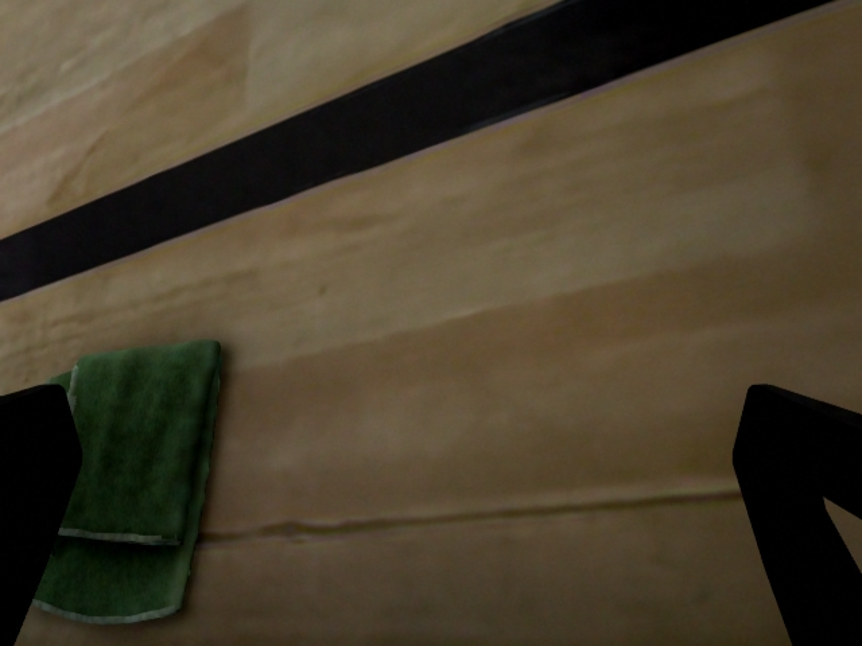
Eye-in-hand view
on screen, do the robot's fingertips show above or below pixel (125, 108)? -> below
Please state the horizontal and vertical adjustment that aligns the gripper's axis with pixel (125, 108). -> 15.5 centimeters left, 1.6 centimeters down
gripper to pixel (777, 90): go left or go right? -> right
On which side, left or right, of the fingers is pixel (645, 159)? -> right
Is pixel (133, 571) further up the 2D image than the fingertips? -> no
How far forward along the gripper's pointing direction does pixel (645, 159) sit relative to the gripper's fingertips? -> roughly 13.2 centimeters
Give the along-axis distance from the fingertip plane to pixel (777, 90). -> roughly 12.6 centimeters
